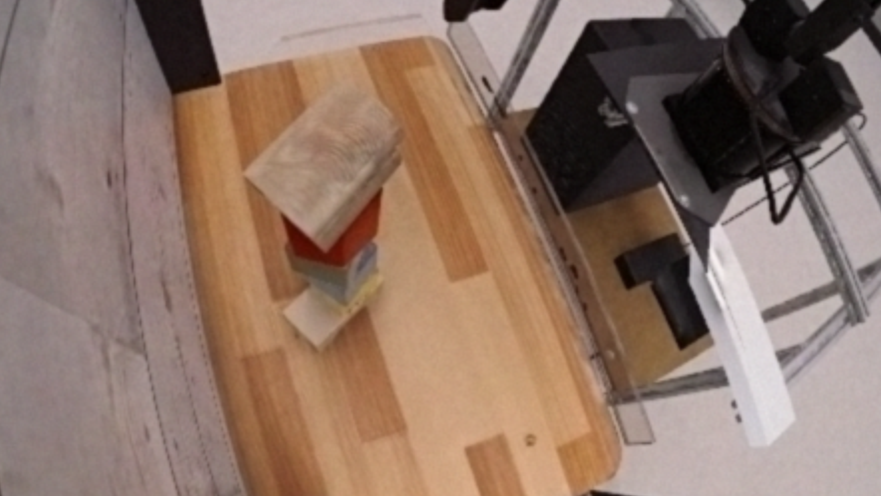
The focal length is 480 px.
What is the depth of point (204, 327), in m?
0.296
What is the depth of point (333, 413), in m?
0.282
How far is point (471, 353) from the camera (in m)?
0.305
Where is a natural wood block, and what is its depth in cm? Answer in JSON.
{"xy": [329, 182], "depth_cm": 13.9}
